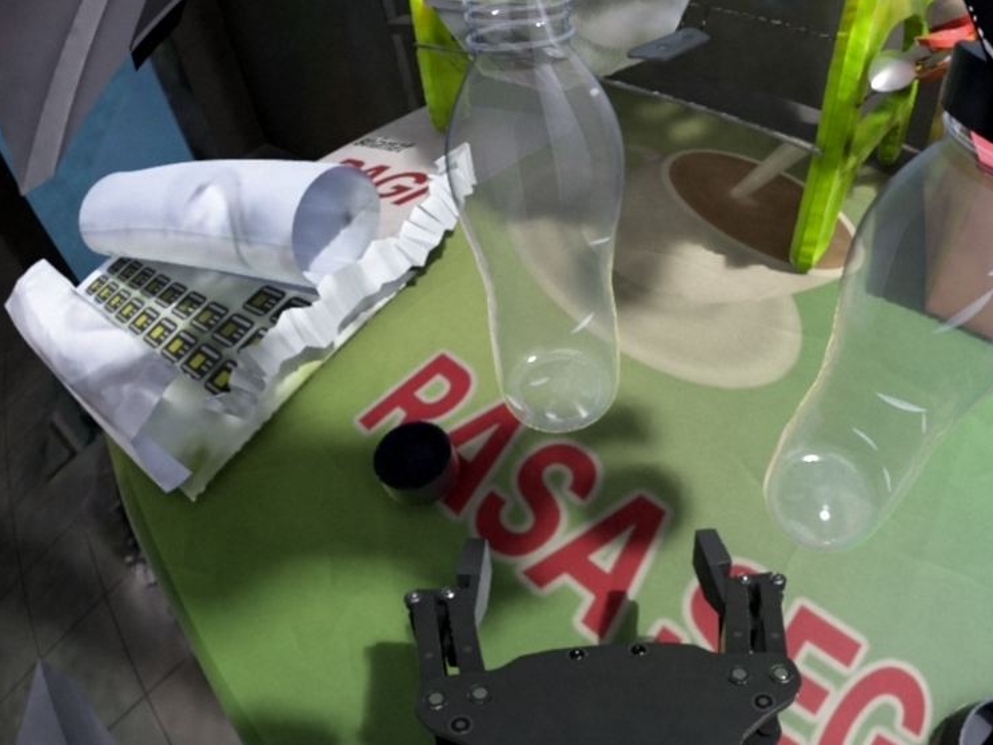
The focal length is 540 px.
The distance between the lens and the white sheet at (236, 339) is 34.6 centimetres.
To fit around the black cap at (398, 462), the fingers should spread 3.9 centimetres.
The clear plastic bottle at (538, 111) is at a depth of 15.3 centimetres.
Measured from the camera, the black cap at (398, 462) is 27.4 centimetres away.
